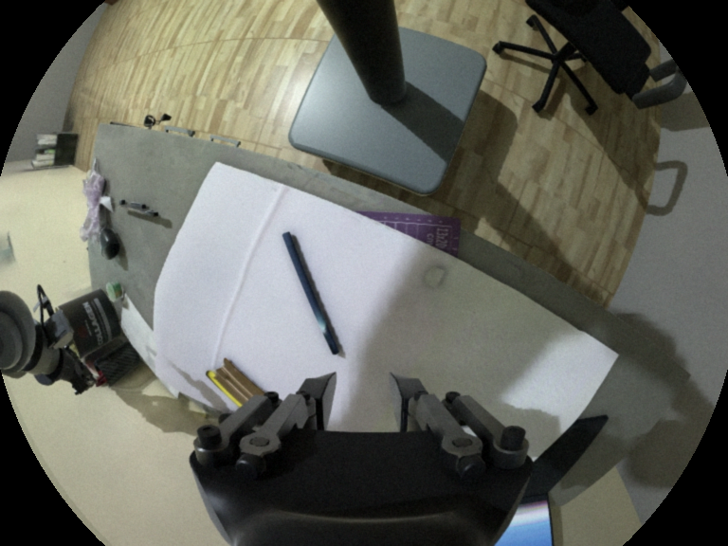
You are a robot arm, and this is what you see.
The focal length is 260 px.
Query: Determine whether the dark blue pen at x=296, y=259 is positioned at a distance of less than 10 cm from the camera.
A) No B) Yes
Result: A
Query: depth of point x=229, y=181
A) 6.9 cm B) 24.9 cm C) 13.1 cm D) 47.2 cm
Result: B
Query: What is the distance between the camera and the purple cutting mat at x=433, y=225?
A) 34.7 cm B) 22.9 cm
Result: B
Query: How far does the black cylindrical container at x=120, y=363 lie from the point of view of this shot?
A) 36.0 cm B) 21.8 cm C) 98.1 cm D) 59.4 cm
Result: A
Query: Find the depth of the black office chair at x=590, y=108.
A) 47.0 cm B) 69.8 cm C) 103.9 cm
Result: B
Query: Which object lies further away from the lens, point x=391, y=368 or point x=90, y=327?
A) point x=391, y=368 B) point x=90, y=327
Result: B
